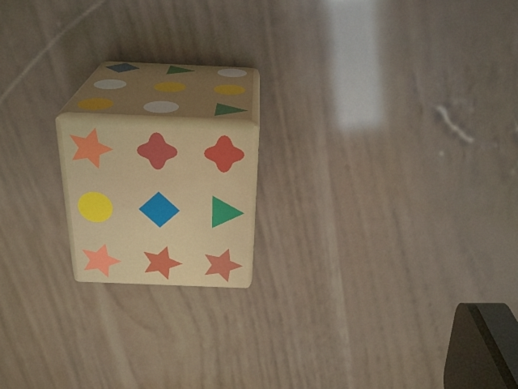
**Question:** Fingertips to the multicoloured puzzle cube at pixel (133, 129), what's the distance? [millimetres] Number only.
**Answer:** 75

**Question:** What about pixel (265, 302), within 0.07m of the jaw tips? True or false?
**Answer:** False

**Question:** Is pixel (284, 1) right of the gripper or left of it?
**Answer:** right

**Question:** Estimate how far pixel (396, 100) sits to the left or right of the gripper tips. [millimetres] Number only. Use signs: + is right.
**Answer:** 61

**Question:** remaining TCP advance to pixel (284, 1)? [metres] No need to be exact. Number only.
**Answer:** 0.13

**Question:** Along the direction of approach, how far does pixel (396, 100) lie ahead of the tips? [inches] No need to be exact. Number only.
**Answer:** 5

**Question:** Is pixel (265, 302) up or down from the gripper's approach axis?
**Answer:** down

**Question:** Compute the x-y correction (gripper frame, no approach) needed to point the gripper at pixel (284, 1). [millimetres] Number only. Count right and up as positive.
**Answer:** 18, 34

